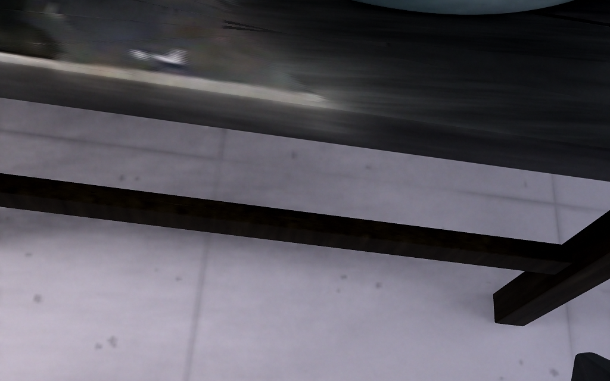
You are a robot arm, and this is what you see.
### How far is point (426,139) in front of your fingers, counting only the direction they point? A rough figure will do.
23 cm.

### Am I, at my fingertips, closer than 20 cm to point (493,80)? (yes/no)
No.

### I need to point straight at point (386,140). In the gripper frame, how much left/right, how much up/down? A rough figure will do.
5 cm right, then 4 cm down.

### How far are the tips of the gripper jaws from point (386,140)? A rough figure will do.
24 cm.

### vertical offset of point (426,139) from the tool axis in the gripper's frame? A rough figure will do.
3 cm down.

